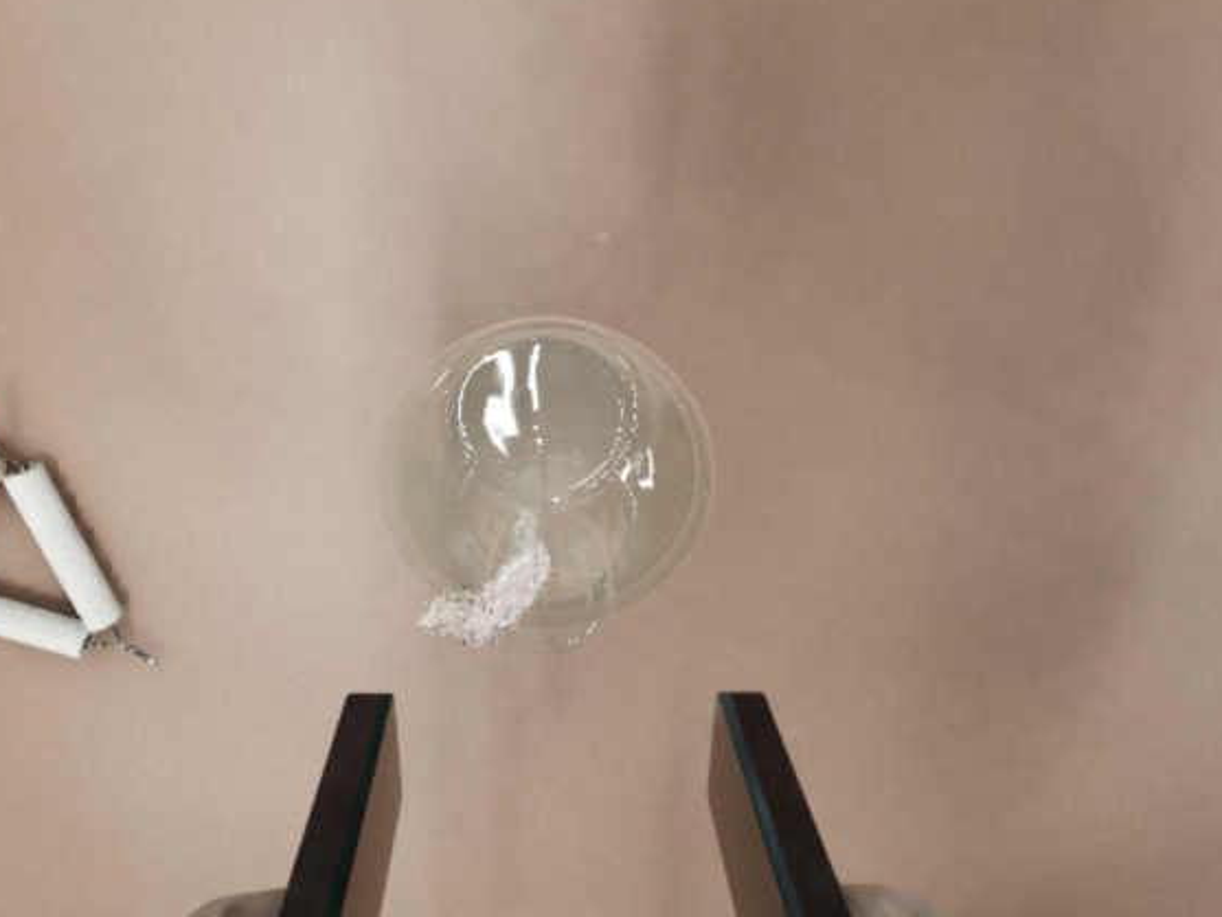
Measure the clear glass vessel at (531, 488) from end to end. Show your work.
Real size ≈ 7.6 cm
Opposite edges: (390, 535), (708, 430)
Size in the image = √((708 - 390)² + (535 - 430)²) = 335 px
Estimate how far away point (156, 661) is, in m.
0.246
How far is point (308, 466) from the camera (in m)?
0.227
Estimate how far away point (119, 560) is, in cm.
23.8
